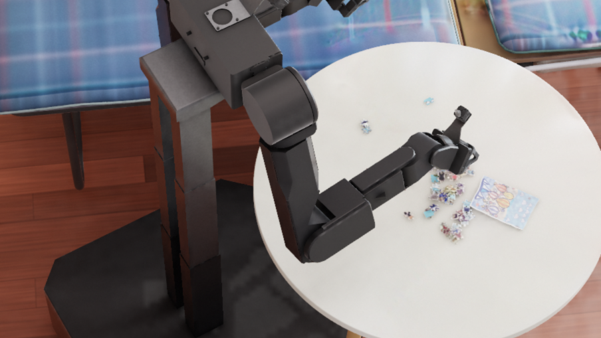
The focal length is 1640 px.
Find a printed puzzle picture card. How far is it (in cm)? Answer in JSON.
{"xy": [501, 202], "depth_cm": 364.2}
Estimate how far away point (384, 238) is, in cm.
359.6
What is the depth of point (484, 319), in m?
3.484
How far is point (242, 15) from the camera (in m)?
3.182
